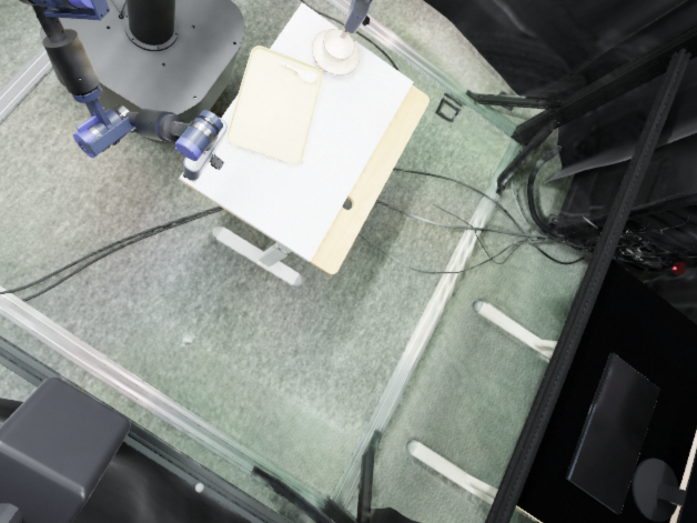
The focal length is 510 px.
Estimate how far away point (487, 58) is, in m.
2.800
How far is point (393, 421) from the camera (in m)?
2.291
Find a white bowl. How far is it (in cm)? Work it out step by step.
Position in the image: (333, 50)
Endpoints: (325, 34), (349, 58)
Size in the image = sqrt((349 - 325)^2 + (58 - 34)^2) = 34 px
True size: about 12.2 cm
Depth = focal length * true size / size in the image = 510 * 12.2 / 34 = 183.0 cm
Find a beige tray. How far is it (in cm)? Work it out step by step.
Position in the image: (279, 103)
Endpoints: (238, 93), (314, 116)
Size in the image = sqrt((314 - 238)^2 + (116 - 93)^2) = 79 px
True size: about 26.7 cm
Depth = focal length * true size / size in the image = 510 * 26.7 / 79 = 172.4 cm
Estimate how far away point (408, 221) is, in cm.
250.2
